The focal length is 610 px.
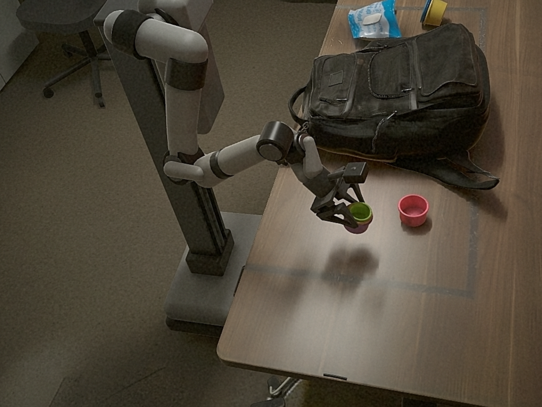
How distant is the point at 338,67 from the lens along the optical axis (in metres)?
1.590

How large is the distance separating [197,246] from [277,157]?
0.977m

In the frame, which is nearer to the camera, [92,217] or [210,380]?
[210,380]

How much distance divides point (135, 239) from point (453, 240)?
1630mm

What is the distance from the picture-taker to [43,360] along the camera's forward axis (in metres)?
2.313

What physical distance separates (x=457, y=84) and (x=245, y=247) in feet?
3.619

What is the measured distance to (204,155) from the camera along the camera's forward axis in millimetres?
1415

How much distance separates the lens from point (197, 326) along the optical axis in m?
2.179

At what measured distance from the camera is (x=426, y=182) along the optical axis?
1463 millimetres

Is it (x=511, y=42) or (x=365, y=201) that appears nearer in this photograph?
(x=365, y=201)

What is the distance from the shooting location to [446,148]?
145.4 cm

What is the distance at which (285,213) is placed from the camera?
4.805 ft

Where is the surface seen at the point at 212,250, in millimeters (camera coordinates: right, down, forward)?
(-202, 162, 2124)

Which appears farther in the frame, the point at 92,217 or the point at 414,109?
the point at 92,217

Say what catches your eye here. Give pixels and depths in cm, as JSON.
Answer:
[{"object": "black backpack", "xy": [382, 102], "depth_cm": 147.3}, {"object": "pink round container", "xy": [413, 208], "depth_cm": 141.6}, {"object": "yellow round container", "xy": [437, 13], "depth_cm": 181.2}, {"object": "green round container", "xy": [362, 208], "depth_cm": 132.4}]

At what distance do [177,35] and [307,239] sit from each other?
52.7cm

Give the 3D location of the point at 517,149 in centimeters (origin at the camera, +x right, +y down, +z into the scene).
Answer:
(59.8, -13.1, 149.0)

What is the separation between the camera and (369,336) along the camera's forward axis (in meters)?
1.223
